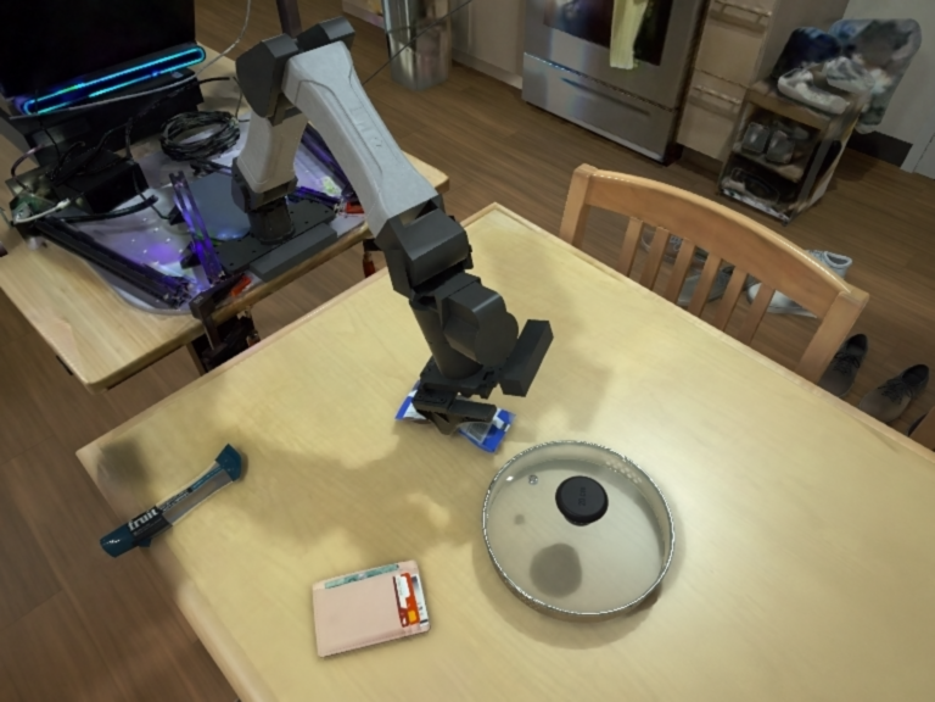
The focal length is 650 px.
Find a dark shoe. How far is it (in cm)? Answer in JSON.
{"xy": [886, 396], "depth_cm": 175.9}
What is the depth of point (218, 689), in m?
1.337
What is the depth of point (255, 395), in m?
0.870
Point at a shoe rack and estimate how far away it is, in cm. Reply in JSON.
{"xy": [778, 151], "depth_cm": 222.8}
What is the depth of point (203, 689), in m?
1.338
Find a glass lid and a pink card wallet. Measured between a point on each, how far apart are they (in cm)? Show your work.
Glass lid: pixel (576, 506), depth ~ 66.0 cm
Pink card wallet: pixel (371, 597), depth ~ 66.9 cm
Difference in the image plane ~ 23.0 cm
Depth difference = 66.9 - 66.0 = 0.9 cm
Total distance = sqrt(difference in the image plane**2 + depth difference**2) = sqrt(23.0**2 + 0.9**2) = 23.0 cm
